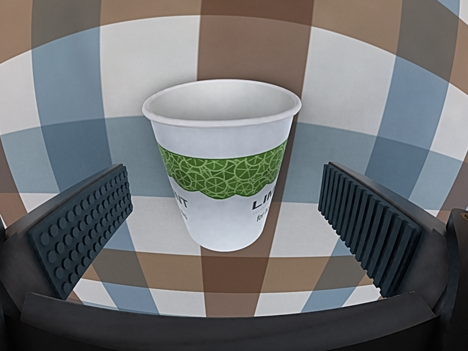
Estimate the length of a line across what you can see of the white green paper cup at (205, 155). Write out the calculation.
Physical size ≈ 5.6 cm
Edges: (156, 140), (277, 178)
Size in the image = √((277 − 156)² + (178 − 140)²) = 127 px
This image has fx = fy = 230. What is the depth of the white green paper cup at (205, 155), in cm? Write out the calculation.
Distance = focal length × physical size / size in the image = 230 × 5.6 / 127 = 10.1 cm
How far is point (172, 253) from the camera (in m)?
0.20
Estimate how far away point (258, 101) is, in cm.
12.1
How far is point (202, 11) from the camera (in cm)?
9.4
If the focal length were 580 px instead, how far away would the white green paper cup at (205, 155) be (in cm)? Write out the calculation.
Distance = focal length × physical size / size in the image = 580 × 5.6 / 127 = 25.6 cm
